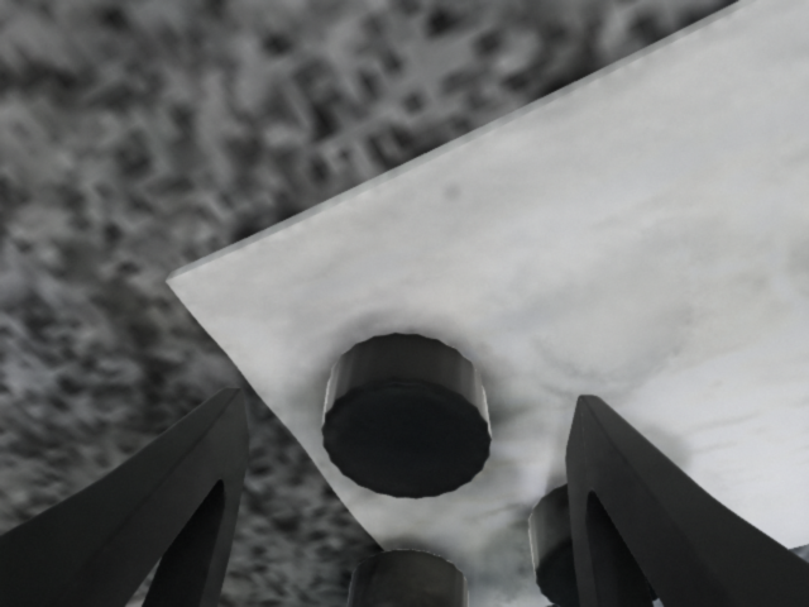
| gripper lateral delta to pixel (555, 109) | 2 cm to the right |
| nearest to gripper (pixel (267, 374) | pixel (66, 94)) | pixel (267, 374) |
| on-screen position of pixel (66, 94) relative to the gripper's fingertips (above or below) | above |
